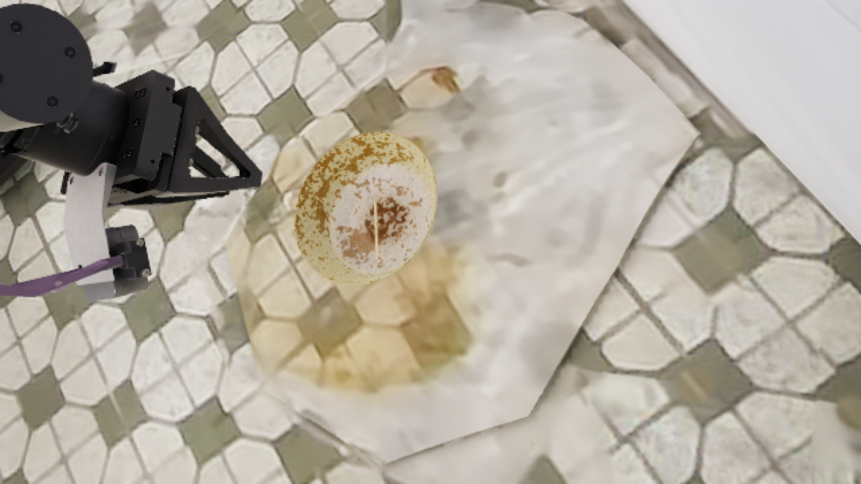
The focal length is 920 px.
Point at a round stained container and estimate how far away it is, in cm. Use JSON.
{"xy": [341, 248], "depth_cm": 68.5}
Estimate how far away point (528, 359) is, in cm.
61.6
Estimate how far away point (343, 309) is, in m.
0.678
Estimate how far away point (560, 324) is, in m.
0.614
